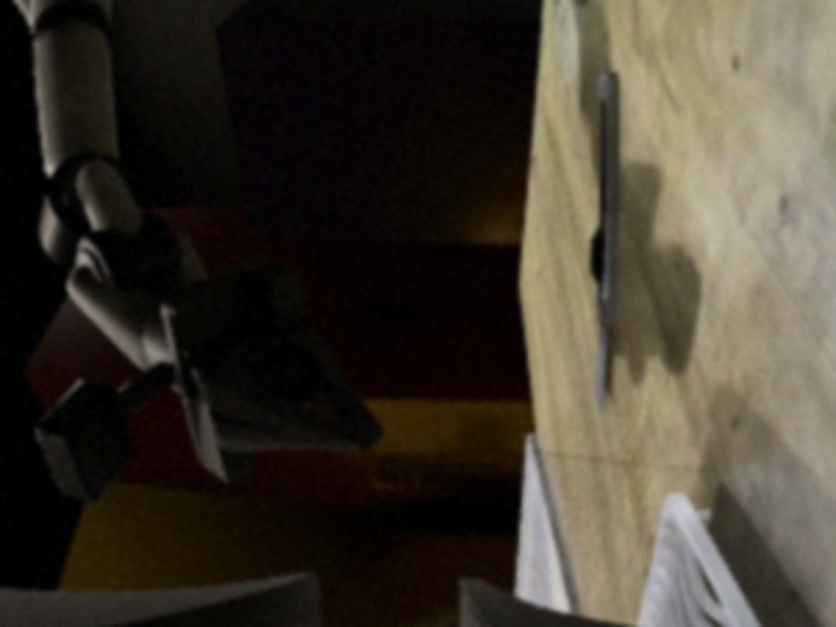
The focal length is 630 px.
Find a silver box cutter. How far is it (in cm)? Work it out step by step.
Position in the image: (609, 167)
Opposite edges: (604, 72), (604, 390)
Span in pixels = 390 - 72 = 318 px
Real span ≈ 18.8 cm
Distance from the camera = focal length · real span / span in pixels = 630 · 18.8 / 318 = 37.2 cm
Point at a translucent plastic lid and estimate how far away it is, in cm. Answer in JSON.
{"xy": [542, 489], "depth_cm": 17.2}
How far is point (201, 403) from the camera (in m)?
0.282
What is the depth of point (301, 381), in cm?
30.0
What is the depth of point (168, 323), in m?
0.268
